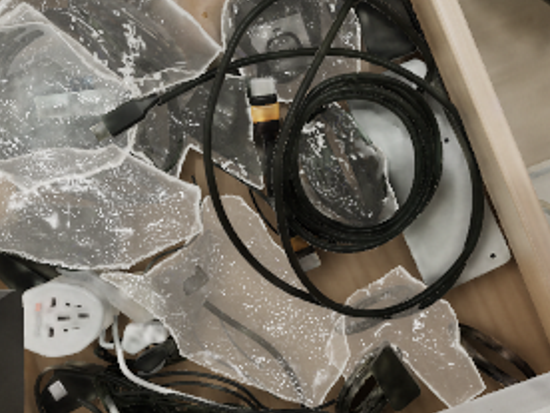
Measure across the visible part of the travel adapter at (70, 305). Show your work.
Actual size ≈ 5.5 cm
Edge pixels: (69, 277), (72, 353)
Size in the image = √((72 - 69)² + (353 - 277)²) = 76 px
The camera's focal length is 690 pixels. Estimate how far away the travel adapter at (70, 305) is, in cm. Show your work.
Depth = focal length × actual size / size in the image = 690 × 5.5 / 76 = 49.9 cm
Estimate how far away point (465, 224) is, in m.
0.515
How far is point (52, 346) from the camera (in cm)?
50.8
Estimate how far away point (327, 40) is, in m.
0.480
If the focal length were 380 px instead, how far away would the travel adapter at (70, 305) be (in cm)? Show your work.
Depth = focal length × actual size / size in the image = 380 × 5.5 / 76 = 27.5 cm
